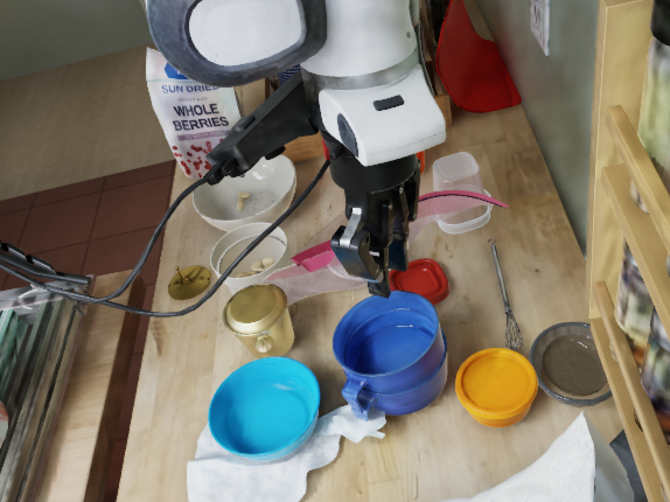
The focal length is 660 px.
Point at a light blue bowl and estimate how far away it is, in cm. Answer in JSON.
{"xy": [251, 422], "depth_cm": 69.7}
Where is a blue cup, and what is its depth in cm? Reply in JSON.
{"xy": [412, 340], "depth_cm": 68.6}
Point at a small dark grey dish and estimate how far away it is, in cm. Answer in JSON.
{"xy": [564, 341], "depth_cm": 67.6}
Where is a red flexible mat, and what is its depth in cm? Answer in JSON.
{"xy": [477, 62], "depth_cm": 103.3}
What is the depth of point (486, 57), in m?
1.05
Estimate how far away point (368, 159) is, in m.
0.45
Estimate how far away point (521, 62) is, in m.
0.92
